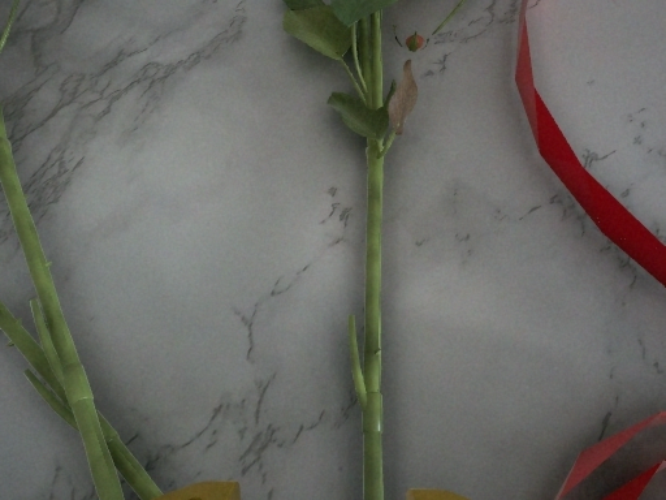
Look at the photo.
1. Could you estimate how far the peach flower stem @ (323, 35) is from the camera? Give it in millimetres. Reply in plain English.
207 mm or so.
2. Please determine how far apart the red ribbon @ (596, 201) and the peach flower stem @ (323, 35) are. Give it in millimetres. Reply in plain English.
117 mm
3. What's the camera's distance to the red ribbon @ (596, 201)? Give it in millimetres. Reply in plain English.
It's roughly 170 mm from the lens.
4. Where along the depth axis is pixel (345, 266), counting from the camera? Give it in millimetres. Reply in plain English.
Estimated at 174 mm.
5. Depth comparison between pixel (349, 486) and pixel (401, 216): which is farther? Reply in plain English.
Pixel (401, 216) is farther.
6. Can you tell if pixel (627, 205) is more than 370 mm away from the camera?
No.
